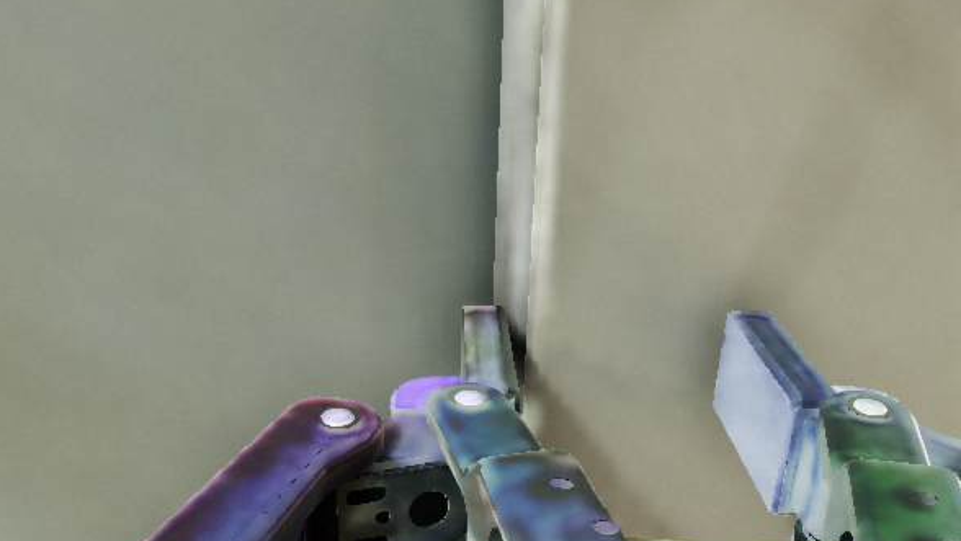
(1) Please tell me the depth of the point at (x=860, y=0) as seen from the camera. In centimetres, please. A rough figure will do. Say it as you would aloud.
Solution: fifteen centimetres
(2) So is the point at (x=780, y=281) left of the fingers, or right of them?
Solution: right
(3) For alignment with the point at (x=867, y=383), how should the TCP move sideways and vertically in the tool frame, in centimetres? A rough figure will do. Say it as you would aloud.
Solution: right: six centimetres, then down: one centimetre
(4) Sideways distance, fingertips to the point at (x=860, y=0), in centimetres? A rough figure will do. Say it as you would aloud.
Solution: right: four centimetres
(5) Let me know the depth of the point at (x=780, y=281). In centimetres, please. A rough figure will do. Say it as you would aloud.
Solution: seventeen centimetres
(6) In this camera frame, is the point at (x=860, y=0) above or below where the gripper is pointing, i.e. should it move up or down?
Solution: up
(7) Could you estimate how far the point at (x=867, y=383) is from the camera, in centimetres? A rough figure will do. Say it as you would aloud.
Solution: nineteen centimetres
